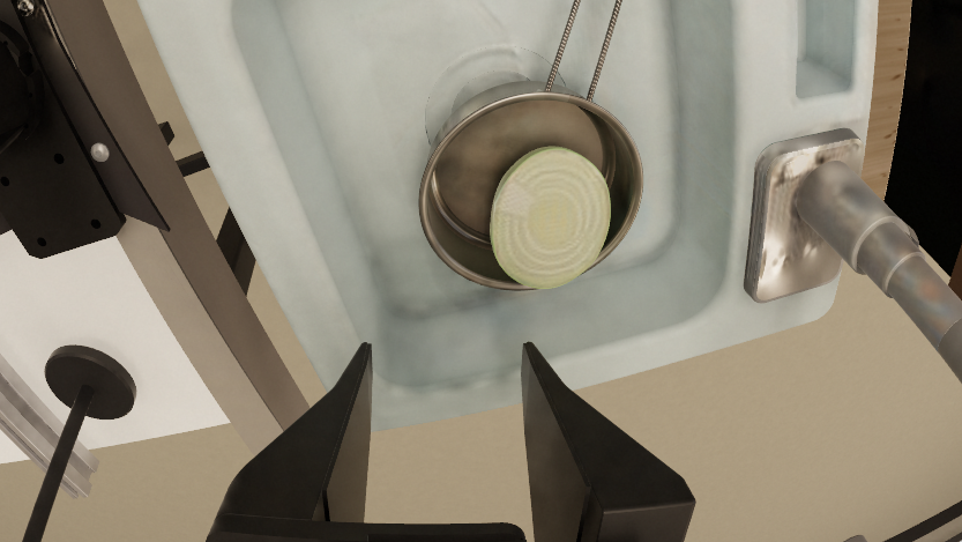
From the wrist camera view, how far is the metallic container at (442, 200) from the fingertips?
My estimate: 119 millimetres.

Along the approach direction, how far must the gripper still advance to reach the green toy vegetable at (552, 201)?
About 84 millimetres along the axis.

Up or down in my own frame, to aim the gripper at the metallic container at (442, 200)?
Move the gripper up.

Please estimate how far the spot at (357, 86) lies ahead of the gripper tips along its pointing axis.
96 millimetres ahead.

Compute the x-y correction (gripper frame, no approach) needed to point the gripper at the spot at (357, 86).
The gripper should go 36 millimetres to the left and 79 millimetres up.

